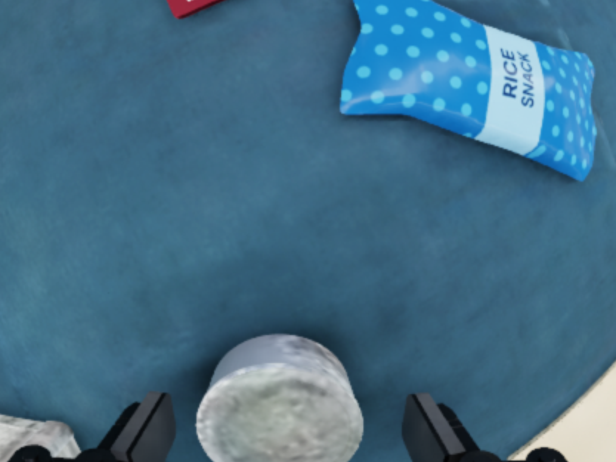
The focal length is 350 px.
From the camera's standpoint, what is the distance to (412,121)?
5.02 inches

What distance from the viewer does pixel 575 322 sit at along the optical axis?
145 mm

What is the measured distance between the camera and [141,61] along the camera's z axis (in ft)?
0.386

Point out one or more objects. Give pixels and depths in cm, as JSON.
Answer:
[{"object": "silver round tin", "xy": [275, 350], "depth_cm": 11.9}, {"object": "blue snack packet", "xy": [401, 61], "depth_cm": 11.2}]

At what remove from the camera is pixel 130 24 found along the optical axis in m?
0.115

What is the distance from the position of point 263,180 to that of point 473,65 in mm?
89

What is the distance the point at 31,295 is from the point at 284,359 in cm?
12.0

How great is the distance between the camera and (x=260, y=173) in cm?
12.6

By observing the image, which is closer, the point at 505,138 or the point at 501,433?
the point at 505,138

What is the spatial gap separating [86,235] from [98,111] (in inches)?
2.01

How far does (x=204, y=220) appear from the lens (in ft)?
0.418

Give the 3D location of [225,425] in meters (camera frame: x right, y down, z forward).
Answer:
(-0.028, 0.068, 0.108)

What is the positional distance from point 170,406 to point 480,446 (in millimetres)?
155

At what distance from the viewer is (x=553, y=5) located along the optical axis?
0.408 feet

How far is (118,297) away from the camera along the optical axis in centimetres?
12.9

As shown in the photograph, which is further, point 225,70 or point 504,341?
point 504,341

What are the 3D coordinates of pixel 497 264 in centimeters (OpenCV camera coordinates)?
(8.1, 1.6, 13.7)
